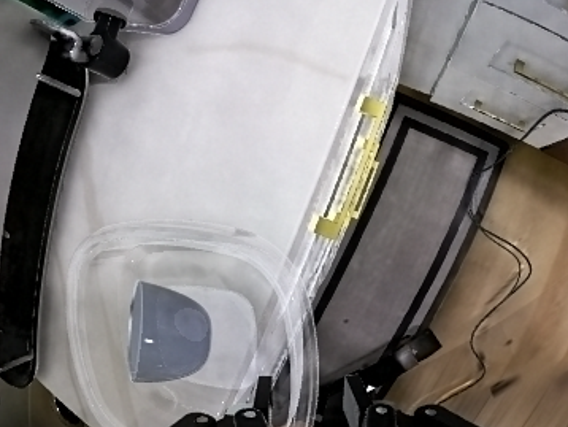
Query: Work out how far the blue cup at (181, 321) is from the camera's viewpoint.
a) 0.18 meters b) 0.13 meters
Result: a) 0.18 meters
Query: Do you think the point at (186, 199) or the drawer at (494, 53) is closer to the camera?
a) the point at (186, 199) b) the drawer at (494, 53)
Result: a) the point at (186, 199)
Query: The point at (502, 24) is how far from the camera?
a) 0.42 meters b) 0.88 meters
Result: a) 0.42 meters
Query: Estimate the camera's range to the point at (389, 121).
a) 0.14 meters b) 1.06 meters c) 0.27 meters d) 0.54 meters
Result: b) 1.06 meters
Query: In this picture, how far from the camera is the point at (115, 167)?
a) 1.11 meters b) 0.52 meters c) 0.24 meters d) 2.37 meters
Result: c) 0.24 meters
Query: Tell me how far it is between the drawer at (494, 53) and the point at (64, 183).
a) 0.68 meters b) 1.43 meters
Result: a) 0.68 meters
